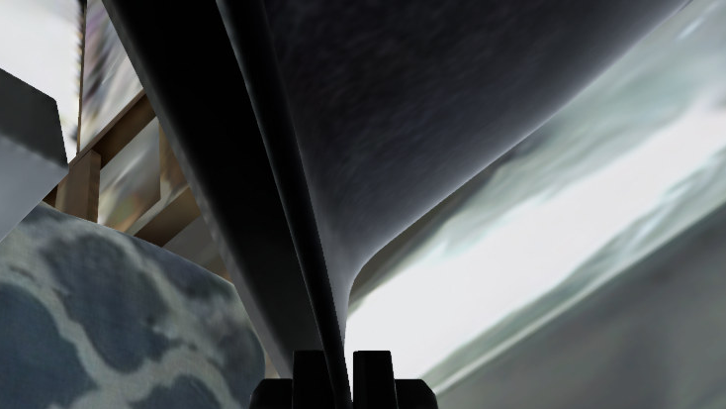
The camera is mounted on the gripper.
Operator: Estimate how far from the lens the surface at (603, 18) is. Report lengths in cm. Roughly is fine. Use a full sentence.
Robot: The depth at the surface at (603, 18) is 14 centimetres.
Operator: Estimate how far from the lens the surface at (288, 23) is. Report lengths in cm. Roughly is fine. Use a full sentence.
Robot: The depth at the surface at (288, 23) is 10 centimetres.
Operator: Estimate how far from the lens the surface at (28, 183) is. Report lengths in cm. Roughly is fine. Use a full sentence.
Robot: The depth at the surface at (28, 183) is 21 centimetres.
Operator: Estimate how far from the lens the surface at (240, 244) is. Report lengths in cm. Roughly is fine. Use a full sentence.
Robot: The depth at the surface at (240, 244) is 27 centimetres.
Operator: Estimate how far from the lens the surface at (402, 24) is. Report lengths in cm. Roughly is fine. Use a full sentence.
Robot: The depth at the surface at (402, 24) is 11 centimetres.
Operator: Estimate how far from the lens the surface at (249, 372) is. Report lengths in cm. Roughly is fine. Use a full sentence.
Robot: The depth at the surface at (249, 372) is 69 centimetres.
